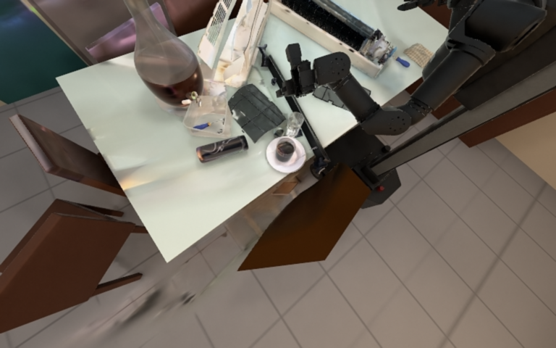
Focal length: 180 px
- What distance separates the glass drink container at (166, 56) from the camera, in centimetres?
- 64.5 cm
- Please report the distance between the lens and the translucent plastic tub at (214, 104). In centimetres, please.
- 84.4 cm
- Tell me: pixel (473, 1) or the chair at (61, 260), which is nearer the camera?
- the chair at (61, 260)
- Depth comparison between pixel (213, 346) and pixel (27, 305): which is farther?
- pixel (213, 346)
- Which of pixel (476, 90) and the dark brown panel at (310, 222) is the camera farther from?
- the dark brown panel at (310, 222)
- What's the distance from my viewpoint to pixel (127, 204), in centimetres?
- 139.9 cm
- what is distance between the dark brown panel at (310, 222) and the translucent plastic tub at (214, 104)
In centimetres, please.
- 80.5 cm
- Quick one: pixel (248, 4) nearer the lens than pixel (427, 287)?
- yes
